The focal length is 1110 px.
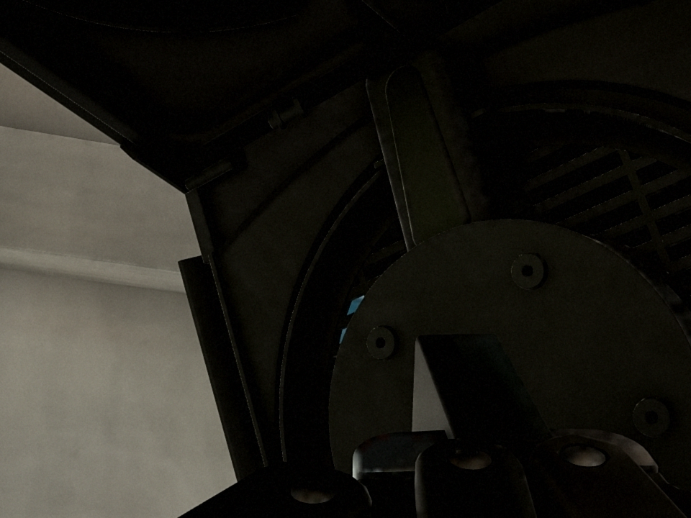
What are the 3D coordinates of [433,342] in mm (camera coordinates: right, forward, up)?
(13, 159, -12)

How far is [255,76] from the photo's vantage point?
28.0cm

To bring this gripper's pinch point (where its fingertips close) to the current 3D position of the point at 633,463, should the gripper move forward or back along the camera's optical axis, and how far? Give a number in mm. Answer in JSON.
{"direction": "back", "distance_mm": 47}

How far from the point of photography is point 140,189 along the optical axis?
2.546 ft

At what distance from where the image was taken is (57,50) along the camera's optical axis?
0.870ft

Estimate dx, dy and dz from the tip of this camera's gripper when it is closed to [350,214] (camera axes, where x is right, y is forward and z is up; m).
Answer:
(-0.015, 0.090, 0.031)

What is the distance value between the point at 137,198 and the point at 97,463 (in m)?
0.19

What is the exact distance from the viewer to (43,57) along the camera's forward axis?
0.26 meters

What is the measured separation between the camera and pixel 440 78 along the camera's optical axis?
0.761 feet

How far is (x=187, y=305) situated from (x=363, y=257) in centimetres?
51.3

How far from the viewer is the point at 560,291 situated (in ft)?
0.68

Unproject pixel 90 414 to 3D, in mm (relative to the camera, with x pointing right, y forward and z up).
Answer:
(-161, 697, -98)

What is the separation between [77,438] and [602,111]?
530 millimetres

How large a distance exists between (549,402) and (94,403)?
53.7 centimetres

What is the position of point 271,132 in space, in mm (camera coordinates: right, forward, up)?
(-19, 280, 32)

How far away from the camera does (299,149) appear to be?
27.5 cm

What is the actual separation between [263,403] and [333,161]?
0.06 meters

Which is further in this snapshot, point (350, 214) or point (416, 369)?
point (350, 214)

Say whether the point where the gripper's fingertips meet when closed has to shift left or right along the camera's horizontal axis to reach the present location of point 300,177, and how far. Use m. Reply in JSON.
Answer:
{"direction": "left", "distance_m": 0.027}

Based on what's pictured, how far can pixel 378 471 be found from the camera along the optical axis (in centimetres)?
12.8

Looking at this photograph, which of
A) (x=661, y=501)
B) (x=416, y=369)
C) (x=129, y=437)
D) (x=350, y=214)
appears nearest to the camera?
(x=661, y=501)

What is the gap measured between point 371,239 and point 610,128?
0.204ft

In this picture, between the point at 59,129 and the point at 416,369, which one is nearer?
the point at 416,369

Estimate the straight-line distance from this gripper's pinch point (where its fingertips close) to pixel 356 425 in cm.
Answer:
6.5

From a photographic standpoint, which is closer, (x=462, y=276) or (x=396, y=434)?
(x=396, y=434)

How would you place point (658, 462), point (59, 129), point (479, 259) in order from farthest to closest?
point (59, 129), point (479, 259), point (658, 462)

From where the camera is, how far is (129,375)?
71.9 centimetres
